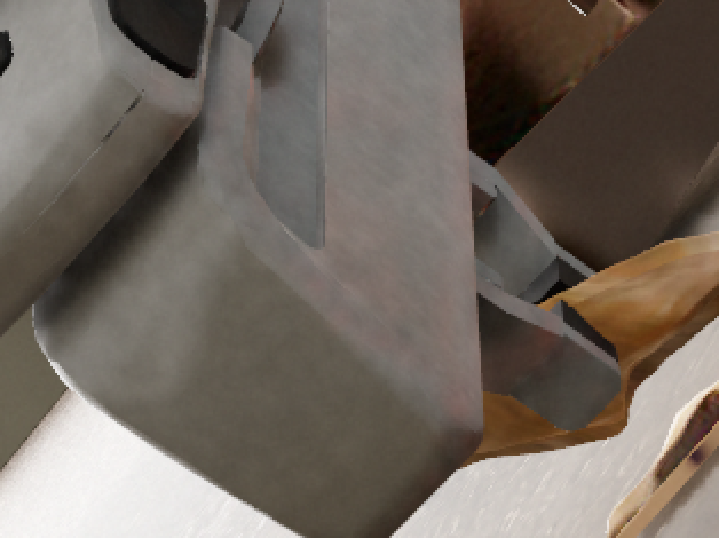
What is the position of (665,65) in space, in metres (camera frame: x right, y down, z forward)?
(0.099, -0.066, 1.171)

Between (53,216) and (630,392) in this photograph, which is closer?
(53,216)

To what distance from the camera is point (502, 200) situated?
75.6 cm

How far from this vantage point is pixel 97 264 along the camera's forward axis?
2.124ft

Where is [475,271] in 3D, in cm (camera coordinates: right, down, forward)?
(2.2, 0.0, 70.0)

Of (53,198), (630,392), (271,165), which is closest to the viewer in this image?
(53,198)

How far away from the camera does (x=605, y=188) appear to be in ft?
3.686

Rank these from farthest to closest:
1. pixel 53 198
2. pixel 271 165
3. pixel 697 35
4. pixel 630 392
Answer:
pixel 697 35 → pixel 630 392 → pixel 271 165 → pixel 53 198

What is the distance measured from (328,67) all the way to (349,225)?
58 millimetres

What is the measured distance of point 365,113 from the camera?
0.717m

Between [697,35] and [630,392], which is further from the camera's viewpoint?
[697,35]

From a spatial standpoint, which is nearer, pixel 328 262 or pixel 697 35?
pixel 328 262

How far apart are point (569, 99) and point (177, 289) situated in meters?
0.513

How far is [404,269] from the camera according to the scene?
67.5cm

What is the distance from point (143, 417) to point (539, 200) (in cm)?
47.0

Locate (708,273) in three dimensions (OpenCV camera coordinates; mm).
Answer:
(71, 1, 738)

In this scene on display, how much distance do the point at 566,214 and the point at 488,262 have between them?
1.149 feet

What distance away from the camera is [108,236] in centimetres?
64.8

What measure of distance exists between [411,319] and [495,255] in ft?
0.332

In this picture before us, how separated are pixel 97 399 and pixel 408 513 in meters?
0.060

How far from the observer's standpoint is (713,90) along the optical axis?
1.177 metres

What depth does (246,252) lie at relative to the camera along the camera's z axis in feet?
2.069

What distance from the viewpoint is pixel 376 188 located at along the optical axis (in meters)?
0.694
